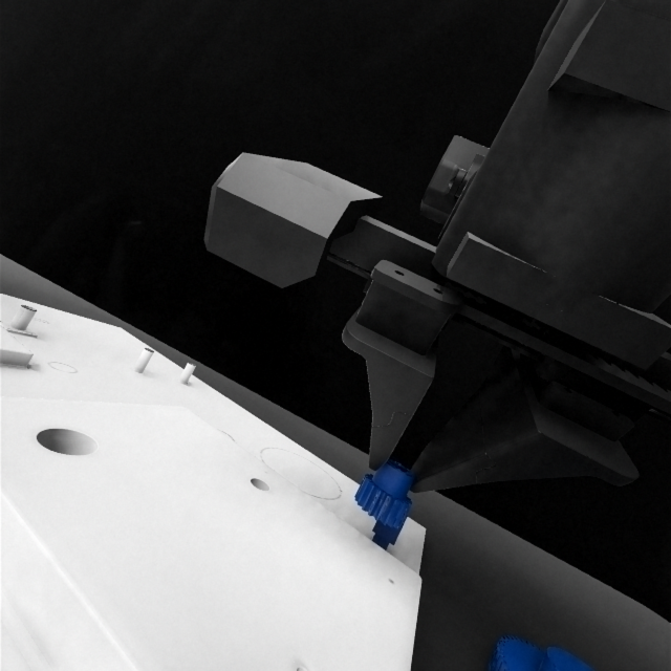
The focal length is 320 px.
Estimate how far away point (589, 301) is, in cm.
7.0
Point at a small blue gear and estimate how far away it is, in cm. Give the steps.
Position in the image: (391, 493)
Edges: (374, 517), (401, 464)
Apparent size = √((401 - 374)² + (517 - 464)²) = 59 px
True size ≈ 2.6 cm
Distance = focal length × true size / apparent size = 320 × 2.6 / 59 = 14.1 cm
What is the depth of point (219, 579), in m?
0.082
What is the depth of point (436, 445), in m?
0.135
